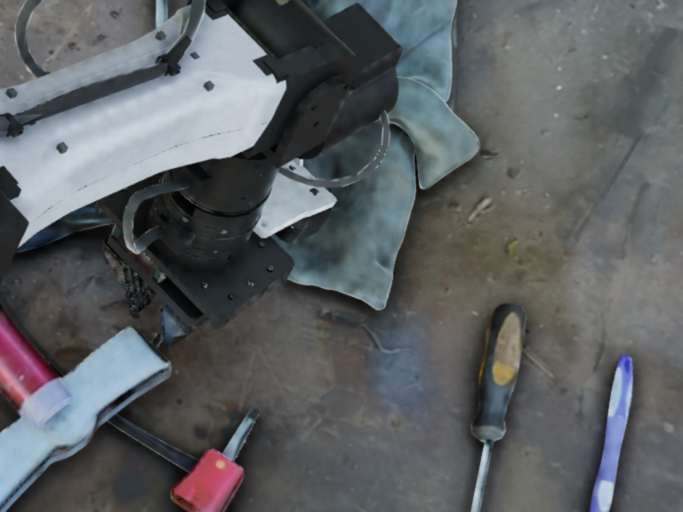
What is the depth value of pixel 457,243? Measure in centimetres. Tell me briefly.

Roughly 119.5 cm from the viewpoint.

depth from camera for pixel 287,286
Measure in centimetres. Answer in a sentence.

The depth is 117.2 cm.

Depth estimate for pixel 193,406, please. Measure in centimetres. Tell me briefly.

Somewhere near 113.5 cm.

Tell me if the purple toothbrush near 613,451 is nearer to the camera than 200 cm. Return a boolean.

true

